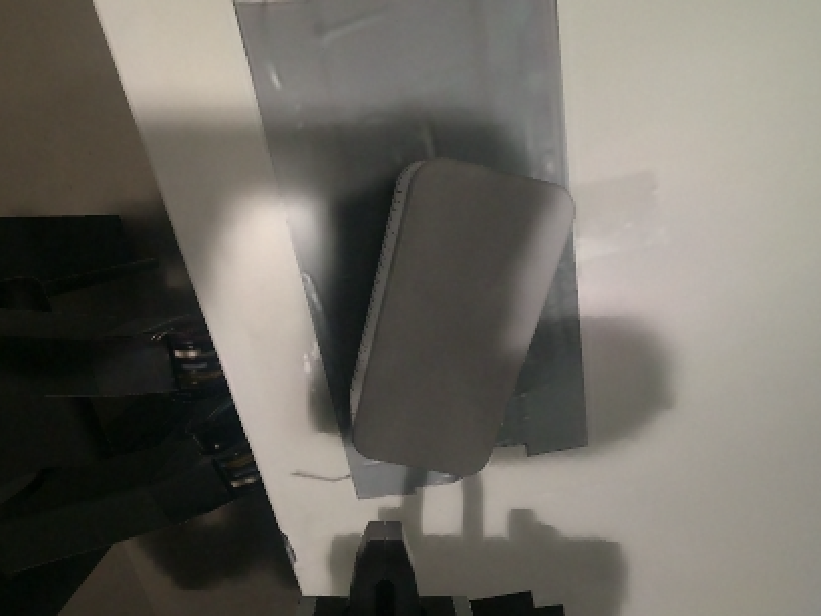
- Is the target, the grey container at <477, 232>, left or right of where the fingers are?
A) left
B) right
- B
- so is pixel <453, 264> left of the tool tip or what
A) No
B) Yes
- A
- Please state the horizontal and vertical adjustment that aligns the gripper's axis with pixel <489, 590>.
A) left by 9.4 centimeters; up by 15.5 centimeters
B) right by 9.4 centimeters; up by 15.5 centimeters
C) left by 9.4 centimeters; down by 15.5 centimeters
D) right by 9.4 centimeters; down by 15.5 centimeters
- D
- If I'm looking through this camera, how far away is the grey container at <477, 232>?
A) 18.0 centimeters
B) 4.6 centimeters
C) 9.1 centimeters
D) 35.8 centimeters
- A
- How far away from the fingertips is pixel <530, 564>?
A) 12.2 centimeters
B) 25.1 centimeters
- B
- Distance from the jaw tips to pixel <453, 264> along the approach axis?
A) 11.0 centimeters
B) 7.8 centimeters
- B
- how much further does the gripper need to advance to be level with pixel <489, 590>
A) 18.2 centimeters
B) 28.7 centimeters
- A
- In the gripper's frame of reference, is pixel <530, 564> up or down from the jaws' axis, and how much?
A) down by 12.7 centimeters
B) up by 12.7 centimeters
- A
